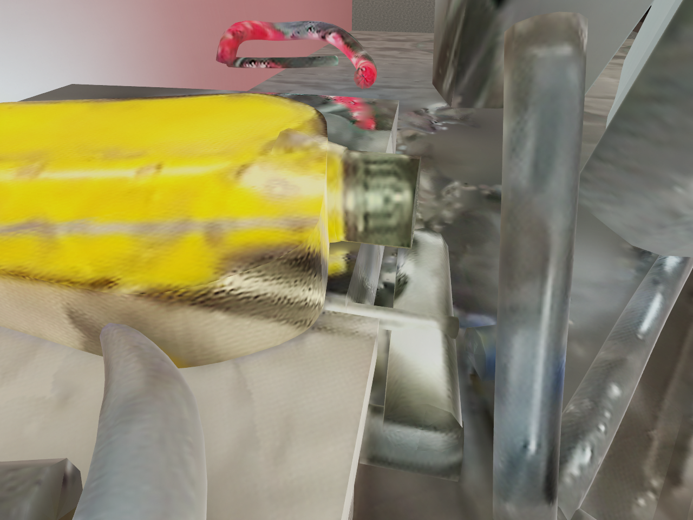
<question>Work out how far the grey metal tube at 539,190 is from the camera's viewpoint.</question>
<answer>Its depth is about 14.6 centimetres.</answer>
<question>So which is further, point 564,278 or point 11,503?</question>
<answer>Farther: point 564,278</answer>
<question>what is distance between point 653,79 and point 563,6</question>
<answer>About 4.4 centimetres, straight-line.</answer>
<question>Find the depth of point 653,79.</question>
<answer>Approximately 15.4 centimetres.</answer>
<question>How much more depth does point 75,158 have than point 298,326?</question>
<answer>By about 3.5 centimetres.</answer>
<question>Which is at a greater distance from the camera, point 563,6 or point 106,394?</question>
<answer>It's point 563,6.</answer>
